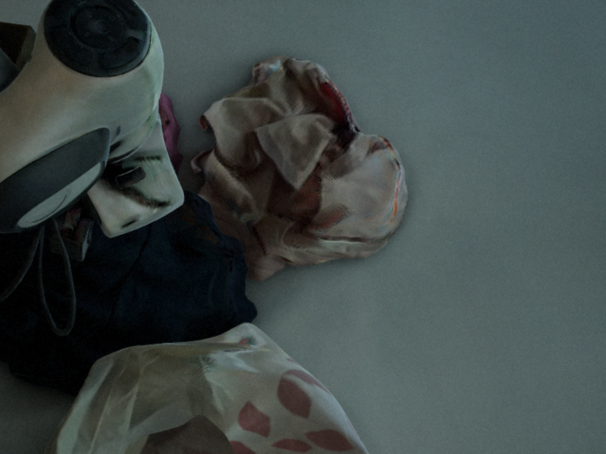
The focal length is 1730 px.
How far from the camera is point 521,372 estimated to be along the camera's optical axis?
5.434 ft

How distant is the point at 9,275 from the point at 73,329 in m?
0.08

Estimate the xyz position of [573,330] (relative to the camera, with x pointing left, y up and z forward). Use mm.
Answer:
(-261, -100, 1675)

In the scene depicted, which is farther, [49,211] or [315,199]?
[315,199]

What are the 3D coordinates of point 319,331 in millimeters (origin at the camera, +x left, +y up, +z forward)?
(-15, -100, 1646)

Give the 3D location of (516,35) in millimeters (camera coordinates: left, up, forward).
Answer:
(-218, 195, 1766)

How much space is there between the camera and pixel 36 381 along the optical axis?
1.58 m

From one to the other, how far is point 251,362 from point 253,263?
0.624 ft

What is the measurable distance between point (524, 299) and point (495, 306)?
0.099 feet

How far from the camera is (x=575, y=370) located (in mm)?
1663

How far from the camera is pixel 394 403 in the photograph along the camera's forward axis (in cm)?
163.2

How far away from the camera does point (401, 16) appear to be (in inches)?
69.22

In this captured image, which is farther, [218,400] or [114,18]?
[218,400]

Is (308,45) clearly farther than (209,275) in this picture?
Yes

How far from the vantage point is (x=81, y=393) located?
4.810 feet

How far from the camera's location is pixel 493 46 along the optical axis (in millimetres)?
1760

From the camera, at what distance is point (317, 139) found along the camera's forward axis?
1.64m

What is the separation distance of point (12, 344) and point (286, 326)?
0.26m

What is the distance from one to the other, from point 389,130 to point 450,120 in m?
0.06

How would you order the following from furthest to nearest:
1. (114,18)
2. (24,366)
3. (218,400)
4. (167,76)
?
(167,76) > (24,366) > (218,400) > (114,18)

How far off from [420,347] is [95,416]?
344mm

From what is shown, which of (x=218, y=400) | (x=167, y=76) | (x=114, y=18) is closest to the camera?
(x=114, y=18)

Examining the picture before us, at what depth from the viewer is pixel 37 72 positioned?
1.10 m
